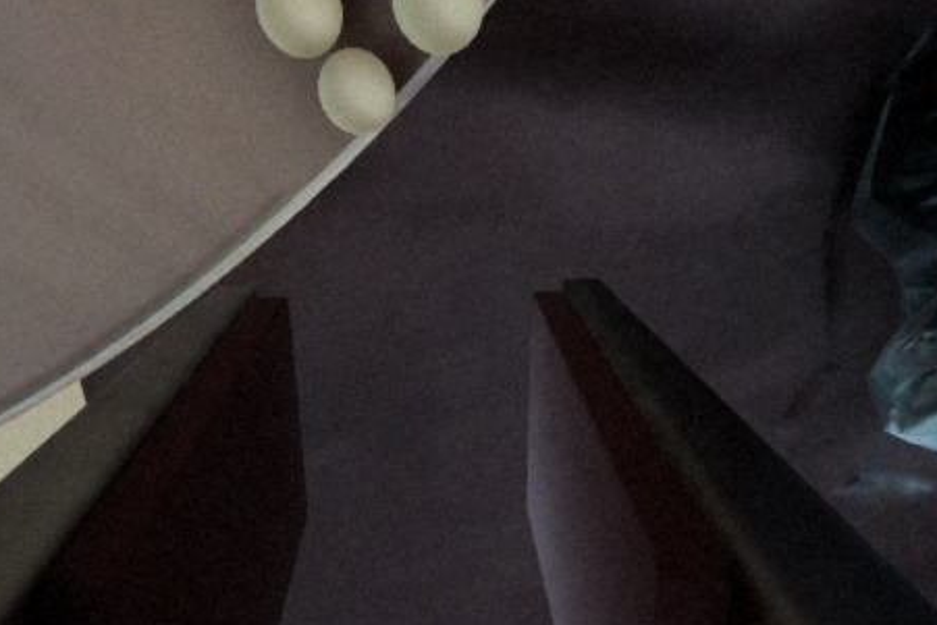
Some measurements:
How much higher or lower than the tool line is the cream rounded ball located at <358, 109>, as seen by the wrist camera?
Up by 2.5cm
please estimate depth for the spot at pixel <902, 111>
Approx. 39.2cm
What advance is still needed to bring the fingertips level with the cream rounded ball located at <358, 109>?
Approx. 4.9cm
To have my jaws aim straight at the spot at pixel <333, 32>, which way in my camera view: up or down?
Up
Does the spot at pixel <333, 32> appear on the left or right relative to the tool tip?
Left
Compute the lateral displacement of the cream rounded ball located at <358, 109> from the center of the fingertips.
Left by 0.8cm
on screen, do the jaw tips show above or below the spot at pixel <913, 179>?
Below
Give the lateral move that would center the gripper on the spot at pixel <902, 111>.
Right by 24.6cm
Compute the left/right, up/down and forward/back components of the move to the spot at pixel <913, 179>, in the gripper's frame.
Right by 24.9cm, down by 2.4cm and forward by 31.9cm
